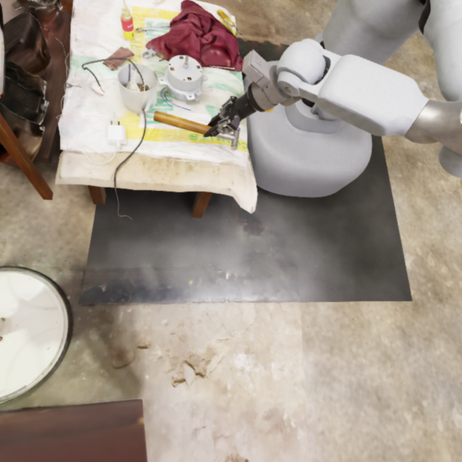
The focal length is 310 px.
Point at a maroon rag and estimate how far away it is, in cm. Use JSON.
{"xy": [220, 49], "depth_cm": 104.9}
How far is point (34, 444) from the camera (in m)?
0.52
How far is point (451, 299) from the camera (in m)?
1.35
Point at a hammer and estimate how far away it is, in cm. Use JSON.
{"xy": [189, 124], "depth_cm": 82.8}
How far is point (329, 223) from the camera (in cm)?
134.6
